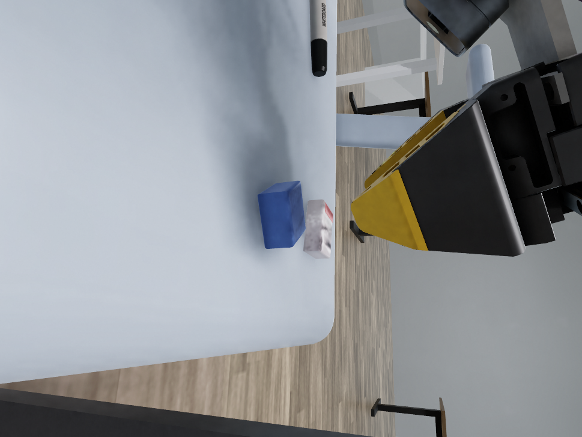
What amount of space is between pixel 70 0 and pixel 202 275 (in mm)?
101

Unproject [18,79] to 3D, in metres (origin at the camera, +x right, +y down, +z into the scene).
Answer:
(-0.064, -0.032, 0.087)

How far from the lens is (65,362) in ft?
0.346

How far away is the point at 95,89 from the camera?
4.23 inches

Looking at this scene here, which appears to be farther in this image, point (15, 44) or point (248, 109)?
point (248, 109)

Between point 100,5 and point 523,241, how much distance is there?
0.166 metres

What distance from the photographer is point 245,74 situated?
0.206 m

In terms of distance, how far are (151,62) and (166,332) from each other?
9.8 centimetres

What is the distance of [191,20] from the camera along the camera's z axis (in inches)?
6.19

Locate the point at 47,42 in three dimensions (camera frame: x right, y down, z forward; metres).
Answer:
(-0.062, -0.045, 0.094)

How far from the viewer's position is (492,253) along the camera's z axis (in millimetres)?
142

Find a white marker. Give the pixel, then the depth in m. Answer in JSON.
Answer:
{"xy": [316, 24], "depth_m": 0.343}

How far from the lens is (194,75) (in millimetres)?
157

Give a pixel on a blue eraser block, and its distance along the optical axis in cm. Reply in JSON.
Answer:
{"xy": [287, 221], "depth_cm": 20.9}

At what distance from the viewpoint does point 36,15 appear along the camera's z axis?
9.2 cm

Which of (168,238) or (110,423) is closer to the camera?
(168,238)

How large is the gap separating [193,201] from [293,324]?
14.6 centimetres

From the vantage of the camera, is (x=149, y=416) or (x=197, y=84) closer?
(x=197, y=84)

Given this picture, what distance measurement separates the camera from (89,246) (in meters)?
0.103
